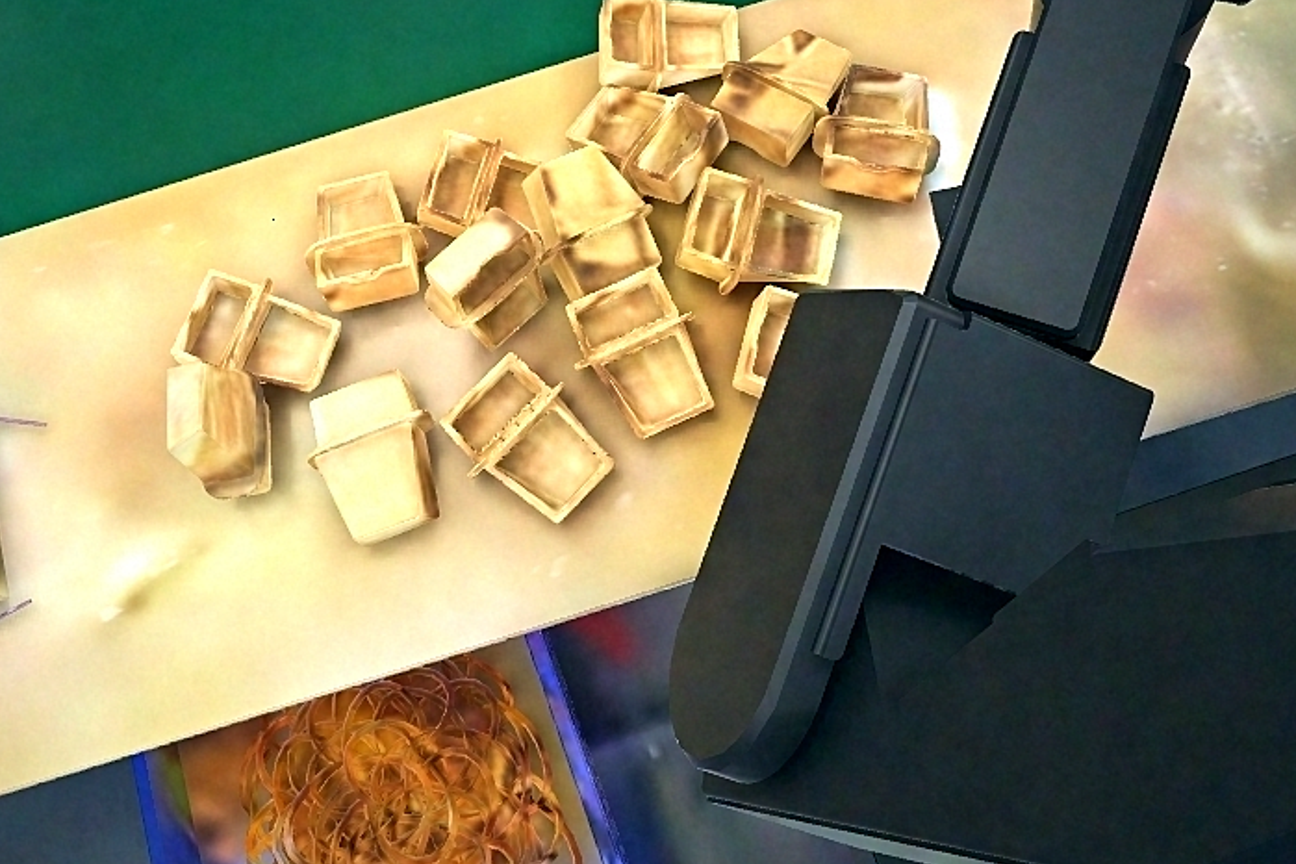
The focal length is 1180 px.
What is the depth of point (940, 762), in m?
0.301
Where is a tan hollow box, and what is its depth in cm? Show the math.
Position in the image: (690, 41)
Edge pixels: (599, 40), (737, 40)
Size in pixels = 737 − 599 = 138 px
Real size ≈ 8.8 cm
Depth = focal length × real size ÷ size in pixels = 1180 × 8.8 ÷ 138 = 75.2 cm
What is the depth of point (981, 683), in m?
0.298
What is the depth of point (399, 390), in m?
0.668
